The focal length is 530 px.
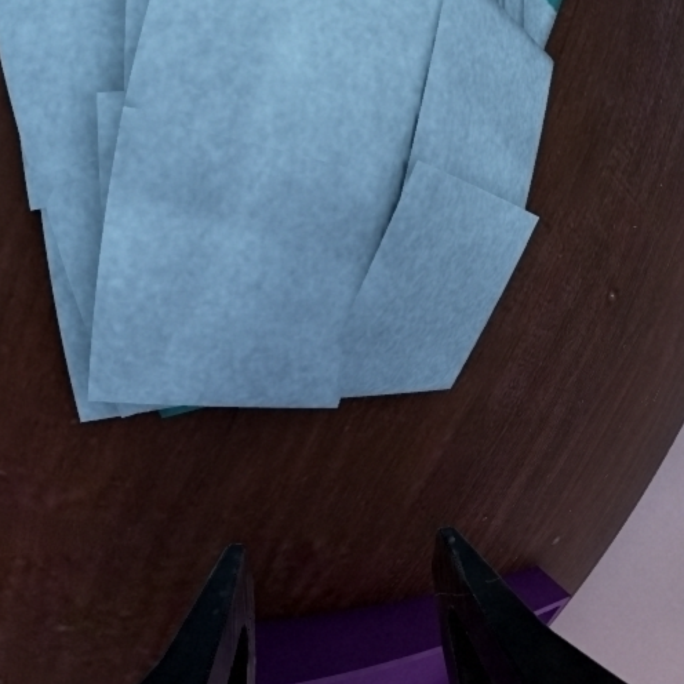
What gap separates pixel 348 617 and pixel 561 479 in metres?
0.183

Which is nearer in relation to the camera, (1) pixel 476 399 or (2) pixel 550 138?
(2) pixel 550 138

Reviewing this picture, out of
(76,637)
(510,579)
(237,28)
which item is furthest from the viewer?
(510,579)

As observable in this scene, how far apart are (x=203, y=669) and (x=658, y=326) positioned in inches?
15.44

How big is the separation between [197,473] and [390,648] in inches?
6.59

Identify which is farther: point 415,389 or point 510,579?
point 510,579

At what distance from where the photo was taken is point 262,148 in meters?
0.127

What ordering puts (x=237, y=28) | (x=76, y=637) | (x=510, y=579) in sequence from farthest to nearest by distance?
(x=510, y=579)
(x=76, y=637)
(x=237, y=28)

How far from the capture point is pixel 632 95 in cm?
23.9

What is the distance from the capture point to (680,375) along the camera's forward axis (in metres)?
0.418

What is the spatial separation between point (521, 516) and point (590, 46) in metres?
0.301

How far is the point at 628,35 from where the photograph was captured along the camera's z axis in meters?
0.221

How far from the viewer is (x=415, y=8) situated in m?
0.128

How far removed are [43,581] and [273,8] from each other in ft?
0.741

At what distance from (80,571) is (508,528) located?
0.908ft

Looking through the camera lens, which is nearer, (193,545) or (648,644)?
(193,545)

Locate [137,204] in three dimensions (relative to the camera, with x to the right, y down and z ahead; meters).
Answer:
(-0.050, -0.033, 0.120)

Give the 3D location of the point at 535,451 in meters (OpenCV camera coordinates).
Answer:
(0.124, 0.071, 0.319)

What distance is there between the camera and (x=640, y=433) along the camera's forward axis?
413 millimetres

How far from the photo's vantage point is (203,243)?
5.19 inches

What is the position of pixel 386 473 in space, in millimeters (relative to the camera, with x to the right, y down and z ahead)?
(22, 64, 251)

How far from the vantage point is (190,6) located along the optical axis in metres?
0.105

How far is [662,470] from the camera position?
519 millimetres
